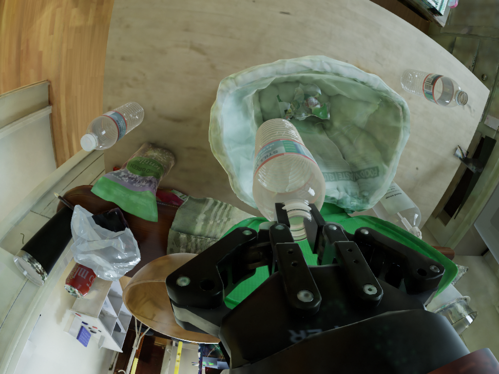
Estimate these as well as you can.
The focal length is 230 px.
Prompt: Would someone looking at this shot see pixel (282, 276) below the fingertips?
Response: yes

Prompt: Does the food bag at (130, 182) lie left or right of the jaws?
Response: left

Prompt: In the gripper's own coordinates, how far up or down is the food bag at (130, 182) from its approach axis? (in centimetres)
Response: down 4.2

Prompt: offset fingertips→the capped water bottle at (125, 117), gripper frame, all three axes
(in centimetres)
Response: left 27.7, up 7.7, forward 25.5

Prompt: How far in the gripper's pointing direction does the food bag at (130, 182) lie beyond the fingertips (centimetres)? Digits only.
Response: 20.9

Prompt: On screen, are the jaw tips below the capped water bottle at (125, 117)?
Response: yes

